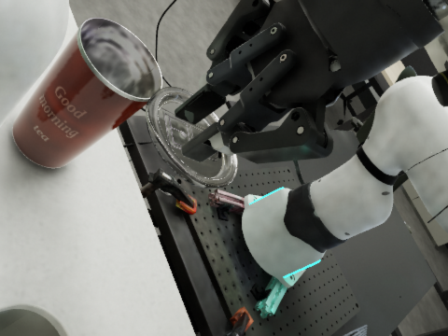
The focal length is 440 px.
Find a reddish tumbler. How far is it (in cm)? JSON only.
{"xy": [119, 65], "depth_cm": 43.7}
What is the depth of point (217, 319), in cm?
71.4
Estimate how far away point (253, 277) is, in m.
0.810
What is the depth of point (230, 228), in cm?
83.4
